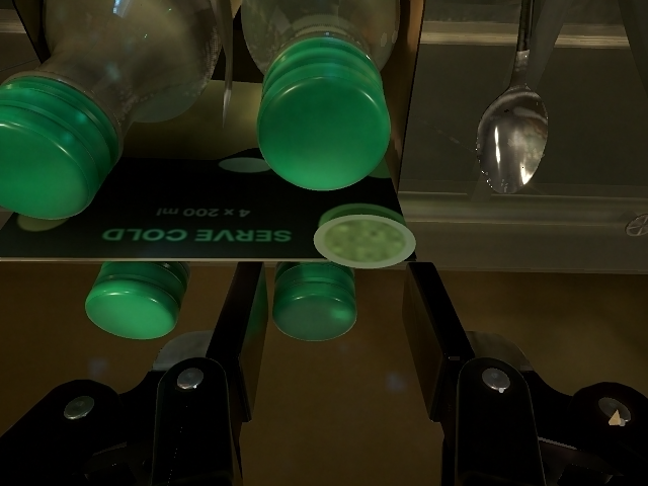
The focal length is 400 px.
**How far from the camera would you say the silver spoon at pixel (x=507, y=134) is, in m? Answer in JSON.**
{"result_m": 0.256}

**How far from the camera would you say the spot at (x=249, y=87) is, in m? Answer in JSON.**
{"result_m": 0.166}

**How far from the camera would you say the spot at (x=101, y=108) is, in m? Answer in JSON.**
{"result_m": 0.086}

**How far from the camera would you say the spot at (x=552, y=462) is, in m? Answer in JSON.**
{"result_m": 0.071}

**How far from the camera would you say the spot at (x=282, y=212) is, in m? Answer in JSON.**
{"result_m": 0.112}

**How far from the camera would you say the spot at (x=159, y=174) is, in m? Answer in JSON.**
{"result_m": 0.121}

